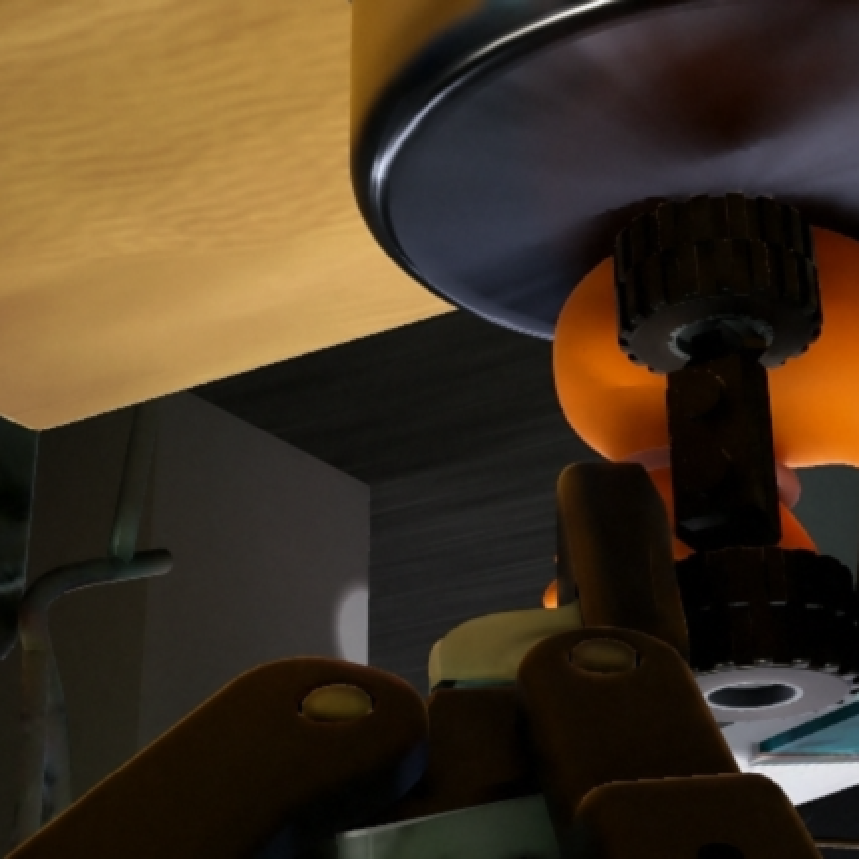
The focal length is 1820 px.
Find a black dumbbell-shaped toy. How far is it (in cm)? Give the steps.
Pixel: (698, 313)
Opposite edges: (705, 193), (765, 719)
Apparent size = √((765 - 705)² + (719 - 193)²) = 529 px
Physical size ≈ 5.1 cm
Distance = focal length · physical size / apparent size = 1820 · 5.1 / 529 = 17.5 cm
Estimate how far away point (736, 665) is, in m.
0.161
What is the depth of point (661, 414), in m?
0.209
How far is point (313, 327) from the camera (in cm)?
49.7
